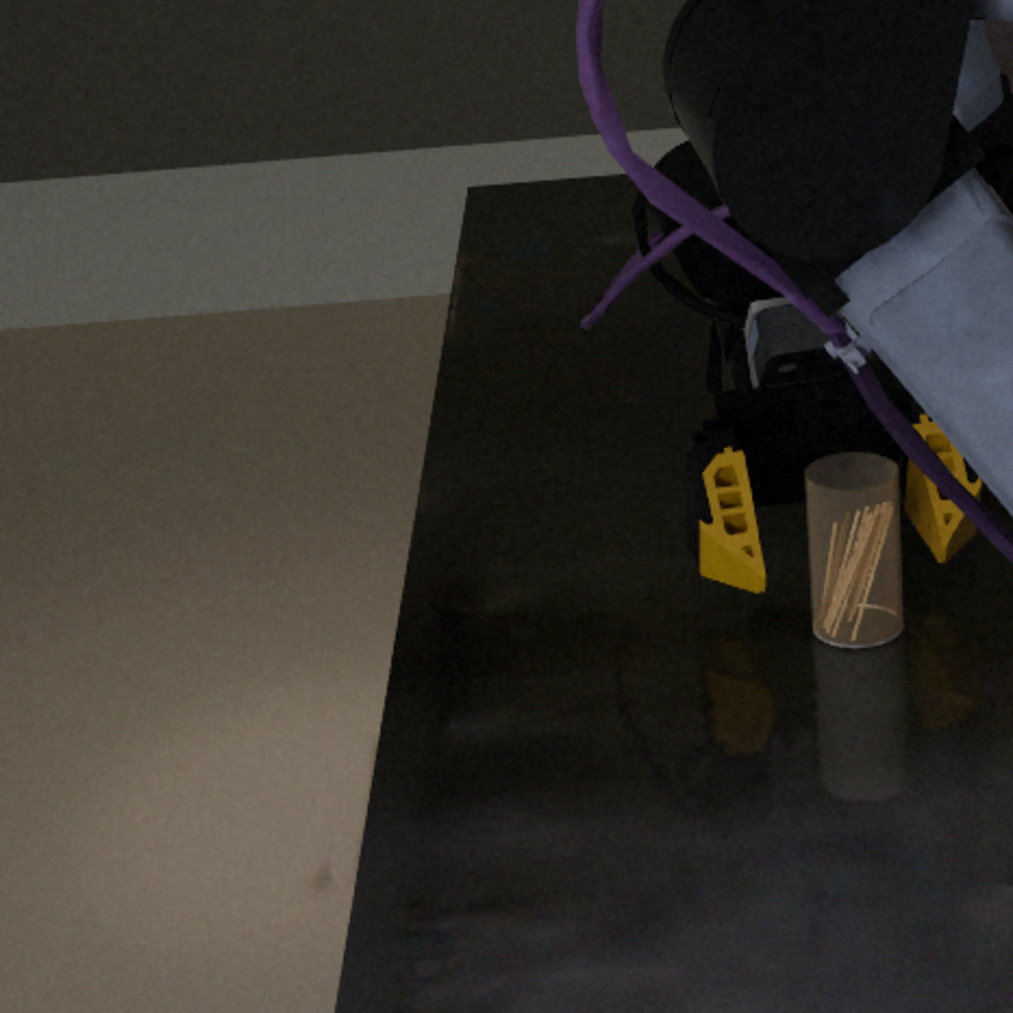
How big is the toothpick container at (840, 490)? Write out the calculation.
Physical span ≈ 8.9 cm
Edges: (851, 452), (857, 647)
Apparent span = √((857 - 851)² + (647 - 452)²) = 195 px
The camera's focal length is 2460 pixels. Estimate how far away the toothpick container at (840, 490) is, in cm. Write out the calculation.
Distance = focal length × physical span / apparent span = 2460 × 8.9 / 195 = 112.3 cm
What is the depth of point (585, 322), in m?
1.210
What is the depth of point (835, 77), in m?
0.640
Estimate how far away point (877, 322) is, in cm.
69.0
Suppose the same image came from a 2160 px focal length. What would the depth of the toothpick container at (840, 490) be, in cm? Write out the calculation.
Distance = focal length × physical span / apparent span = 2160 × 8.9 / 195 = 98.6 cm
